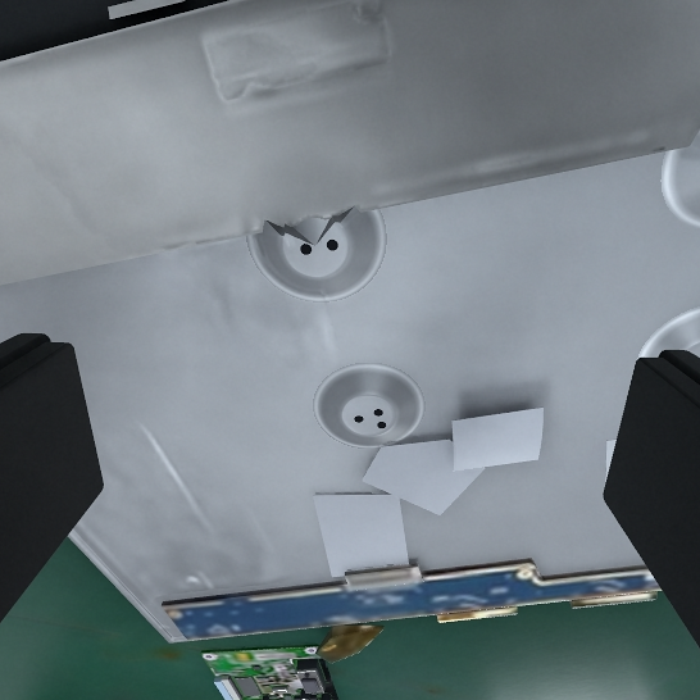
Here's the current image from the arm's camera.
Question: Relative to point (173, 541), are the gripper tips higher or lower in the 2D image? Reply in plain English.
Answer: In the 2D image, the gripper tips appear higher than point (173, 541).

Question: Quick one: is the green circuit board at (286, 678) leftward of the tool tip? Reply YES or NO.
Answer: YES

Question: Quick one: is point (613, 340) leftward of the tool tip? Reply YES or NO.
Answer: NO

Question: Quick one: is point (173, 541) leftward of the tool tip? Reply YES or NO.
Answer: YES

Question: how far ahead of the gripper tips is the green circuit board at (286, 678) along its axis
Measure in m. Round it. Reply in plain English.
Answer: Moving straight along its axis, the tool tip reaches the level of the green circuit board at (286, 678) after 0.18 m.

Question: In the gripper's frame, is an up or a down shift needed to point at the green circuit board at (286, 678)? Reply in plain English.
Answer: For pointing at the green circuit board at (286, 678), the required vertical shift in the tool frame is down.

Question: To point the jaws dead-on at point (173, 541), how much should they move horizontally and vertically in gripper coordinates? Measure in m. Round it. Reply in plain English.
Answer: To line the gripper up with point (173, 541) in its own frame, it should move 0.09 m left and 0.13 m down.

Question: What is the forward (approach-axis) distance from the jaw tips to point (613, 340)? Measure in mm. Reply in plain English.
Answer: The approach depth from the fingertips to point (613, 340) is about 106 mm.

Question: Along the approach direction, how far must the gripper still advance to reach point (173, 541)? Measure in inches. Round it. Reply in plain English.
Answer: Point (173, 541) lies ahead of the gripper tips, along the gripper axis, by 5 in.

